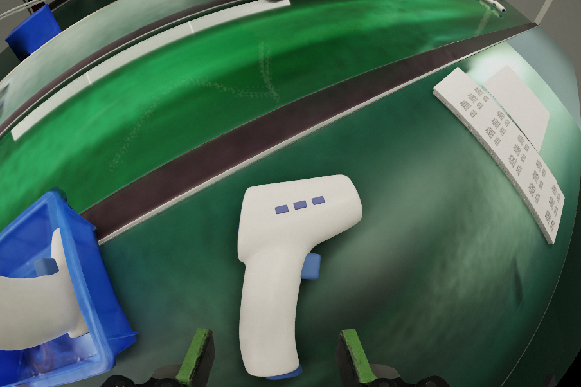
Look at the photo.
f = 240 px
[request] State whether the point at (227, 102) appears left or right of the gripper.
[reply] left
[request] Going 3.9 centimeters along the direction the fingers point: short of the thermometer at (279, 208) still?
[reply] Yes.
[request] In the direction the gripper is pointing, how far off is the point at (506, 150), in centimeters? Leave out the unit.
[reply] 11.0
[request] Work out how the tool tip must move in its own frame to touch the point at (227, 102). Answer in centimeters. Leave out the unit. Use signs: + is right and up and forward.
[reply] [-6.0, 16.6, 18.7]
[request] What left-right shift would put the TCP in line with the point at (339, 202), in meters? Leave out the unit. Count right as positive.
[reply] 0.043
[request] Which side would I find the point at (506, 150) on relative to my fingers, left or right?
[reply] right
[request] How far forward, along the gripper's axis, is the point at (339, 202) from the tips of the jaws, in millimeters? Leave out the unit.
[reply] 53
